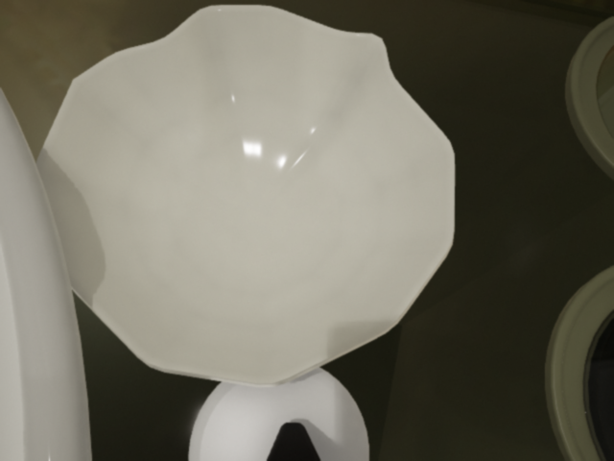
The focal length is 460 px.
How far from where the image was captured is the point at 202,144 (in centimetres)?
13.5

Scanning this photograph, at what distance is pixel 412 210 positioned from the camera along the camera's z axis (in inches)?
4.57

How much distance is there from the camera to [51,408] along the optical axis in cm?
7.8

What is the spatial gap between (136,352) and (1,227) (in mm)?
36

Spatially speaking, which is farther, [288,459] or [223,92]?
[223,92]

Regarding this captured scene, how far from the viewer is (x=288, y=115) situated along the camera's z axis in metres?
0.136

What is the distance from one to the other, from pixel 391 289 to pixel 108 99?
0.087 meters

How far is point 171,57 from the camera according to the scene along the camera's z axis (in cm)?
12.2

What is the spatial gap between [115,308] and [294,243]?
0.050 meters

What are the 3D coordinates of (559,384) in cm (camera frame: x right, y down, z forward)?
(6.8, 4.1, 12.3)

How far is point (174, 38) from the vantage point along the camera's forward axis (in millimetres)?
120

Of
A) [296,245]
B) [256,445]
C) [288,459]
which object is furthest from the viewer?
[296,245]

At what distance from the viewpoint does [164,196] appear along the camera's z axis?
0.130 m

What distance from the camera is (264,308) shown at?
0.118 meters

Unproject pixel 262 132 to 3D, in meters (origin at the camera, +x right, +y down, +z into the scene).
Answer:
(-0.013, -0.030, 0.139)

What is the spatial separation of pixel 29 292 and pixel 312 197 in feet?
0.246

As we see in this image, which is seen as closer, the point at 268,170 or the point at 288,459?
the point at 288,459
